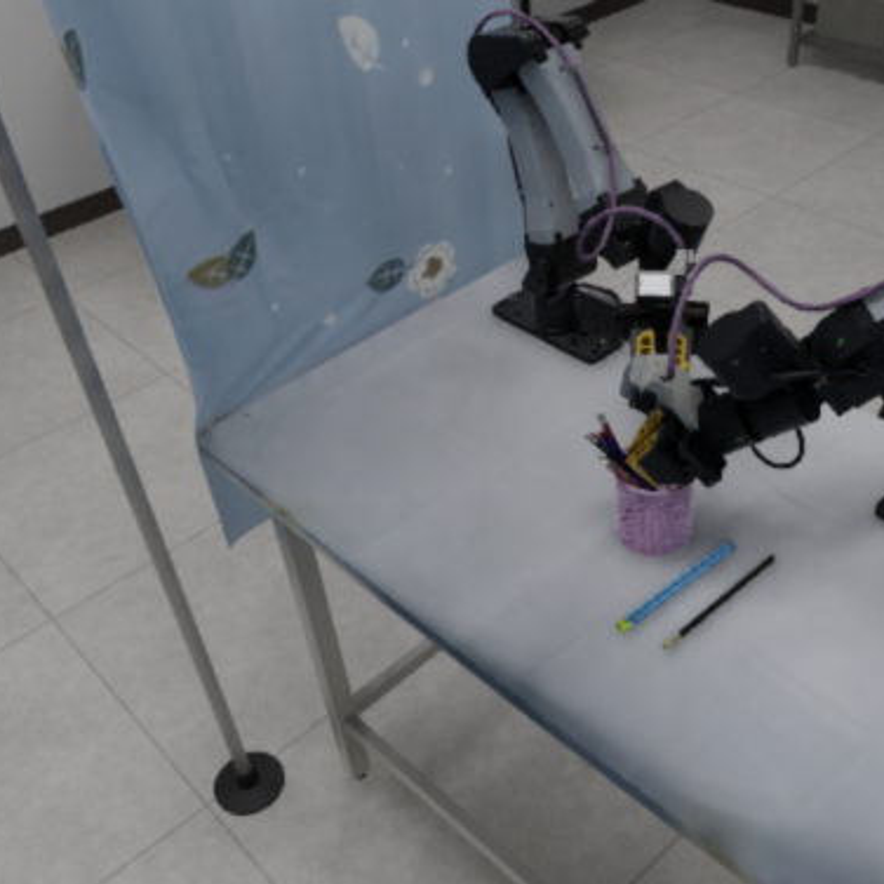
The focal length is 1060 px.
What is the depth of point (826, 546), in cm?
112.8
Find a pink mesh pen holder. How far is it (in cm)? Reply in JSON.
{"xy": [645, 537], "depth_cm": 115.2}
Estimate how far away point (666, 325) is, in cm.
116.7
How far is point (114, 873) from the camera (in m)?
1.701
